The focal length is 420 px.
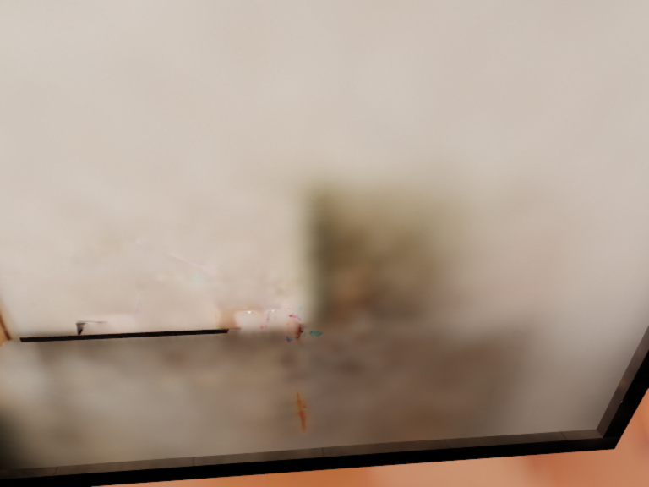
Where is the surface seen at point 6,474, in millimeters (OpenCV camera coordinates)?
(-1416, 1029, 1859)

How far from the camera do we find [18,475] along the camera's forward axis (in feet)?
6.092

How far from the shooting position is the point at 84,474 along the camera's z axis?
187.4 cm

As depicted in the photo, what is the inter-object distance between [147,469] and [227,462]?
1.176ft

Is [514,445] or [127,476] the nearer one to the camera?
[127,476]

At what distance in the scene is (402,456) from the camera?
2.015 metres

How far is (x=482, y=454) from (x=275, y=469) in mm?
1012

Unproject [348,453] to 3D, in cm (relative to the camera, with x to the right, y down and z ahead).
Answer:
(11.4, 99.6, 198.1)

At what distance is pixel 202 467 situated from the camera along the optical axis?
192.3 cm

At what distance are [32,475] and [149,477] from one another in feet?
1.646

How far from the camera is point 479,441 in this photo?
205.0 centimetres

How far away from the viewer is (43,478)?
1.861m

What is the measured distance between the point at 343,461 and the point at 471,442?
2.089 ft

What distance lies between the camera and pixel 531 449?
2076 millimetres

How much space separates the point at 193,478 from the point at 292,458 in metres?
0.475

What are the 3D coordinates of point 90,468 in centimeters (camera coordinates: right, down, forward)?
(-105.8, 101.9, 189.0)

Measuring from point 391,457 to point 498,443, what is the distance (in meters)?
0.530

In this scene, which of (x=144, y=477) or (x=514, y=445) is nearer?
(x=144, y=477)

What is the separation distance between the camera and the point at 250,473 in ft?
6.481

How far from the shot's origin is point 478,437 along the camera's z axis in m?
2.070
